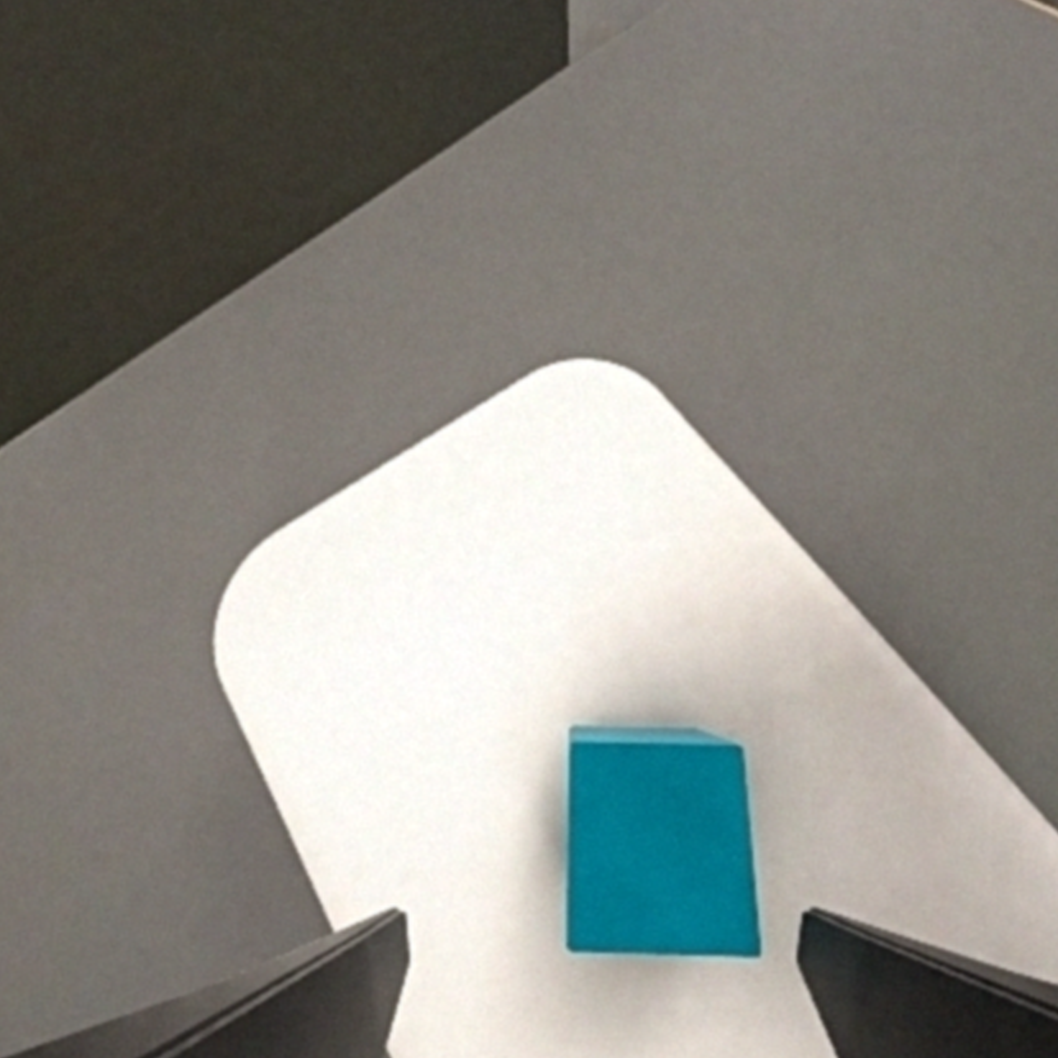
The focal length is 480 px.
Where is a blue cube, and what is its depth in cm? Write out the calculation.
Pixel: (623, 782)
Endpoints: (569, 839), (752, 843)
Size in pixels = sqrt((752 - 569)^2 + (843 - 839)^2) = 183 px
Physical size ≈ 3.9 cm
Distance = focal length * physical size / size in pixels = 480 * 3.9 / 183 = 10.2 cm
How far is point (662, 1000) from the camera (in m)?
0.13
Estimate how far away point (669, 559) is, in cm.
16.3
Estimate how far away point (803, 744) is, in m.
0.14
